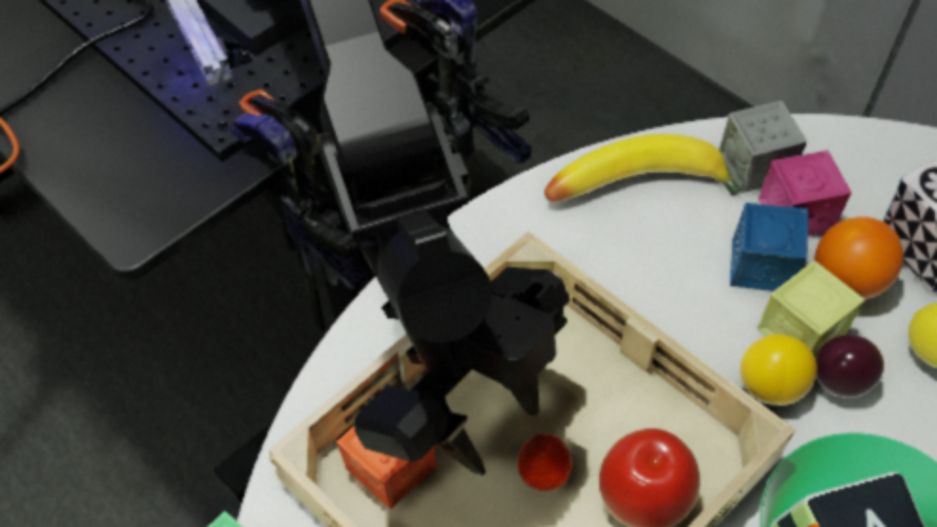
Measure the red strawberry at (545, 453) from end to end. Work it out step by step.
Real size ≈ 4.6 cm
Edges: (545, 432), (545, 490)
Size in pixels = 490 − 432 = 58 px
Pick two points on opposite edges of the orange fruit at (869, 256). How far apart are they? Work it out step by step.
Real size ≈ 6.9 cm
Edges: (831, 227), (897, 278)
Size in pixels = √((897 − 831)² + (278 − 227)²) = 83 px
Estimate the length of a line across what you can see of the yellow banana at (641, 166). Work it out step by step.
Real size ≈ 15.4 cm
Edges: (561, 169), (724, 164)
Size in pixels = √((724 − 561)² + (169 − 164)²) = 163 px
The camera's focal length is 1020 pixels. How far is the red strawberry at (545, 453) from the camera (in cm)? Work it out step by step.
Depth = focal length × real size ÷ size in pixels = 1020 × 4.6 ÷ 58 = 80.9 cm
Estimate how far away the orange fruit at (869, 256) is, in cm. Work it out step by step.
Depth = focal length × real size ÷ size in pixels = 1020 × 6.9 ÷ 83 = 84.8 cm
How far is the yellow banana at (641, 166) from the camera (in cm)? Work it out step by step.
Depth = focal length × real size ÷ size in pixels = 1020 × 15.4 ÷ 163 = 96.4 cm
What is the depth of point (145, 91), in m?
1.029
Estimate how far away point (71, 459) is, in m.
1.694
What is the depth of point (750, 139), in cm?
94.2
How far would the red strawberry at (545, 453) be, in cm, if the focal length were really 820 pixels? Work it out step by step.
Depth = focal length × real size ÷ size in pixels = 820 × 4.6 ÷ 58 = 65.0 cm
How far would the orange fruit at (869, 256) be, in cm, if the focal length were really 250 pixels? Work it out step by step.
Depth = focal length × real size ÷ size in pixels = 250 × 6.9 ÷ 83 = 20.8 cm
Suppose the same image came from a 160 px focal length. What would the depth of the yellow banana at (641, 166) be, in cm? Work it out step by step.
Depth = focal length × real size ÷ size in pixels = 160 × 15.4 ÷ 163 = 15.1 cm
